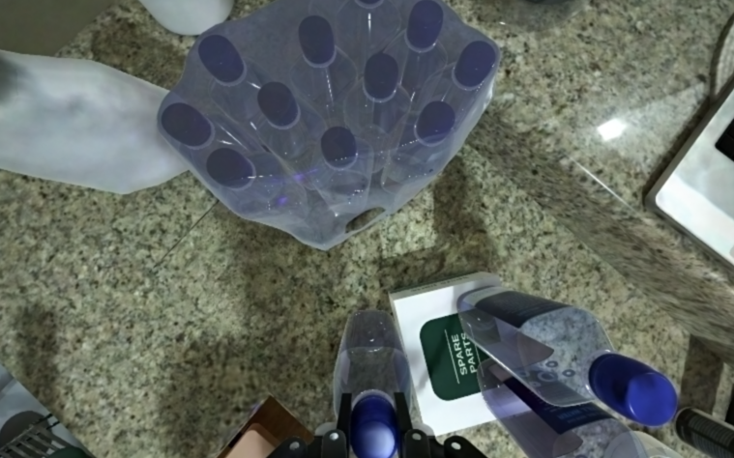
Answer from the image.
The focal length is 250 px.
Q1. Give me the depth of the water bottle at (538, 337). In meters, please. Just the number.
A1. 0.173

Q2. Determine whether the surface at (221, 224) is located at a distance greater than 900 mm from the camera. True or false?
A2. False.

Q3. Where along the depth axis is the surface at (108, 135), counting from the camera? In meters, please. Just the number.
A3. 0.230

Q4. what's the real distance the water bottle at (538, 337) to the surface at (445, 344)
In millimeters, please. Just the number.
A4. 147

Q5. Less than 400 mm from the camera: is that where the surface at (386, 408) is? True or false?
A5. True.

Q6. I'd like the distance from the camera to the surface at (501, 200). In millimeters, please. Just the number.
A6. 388

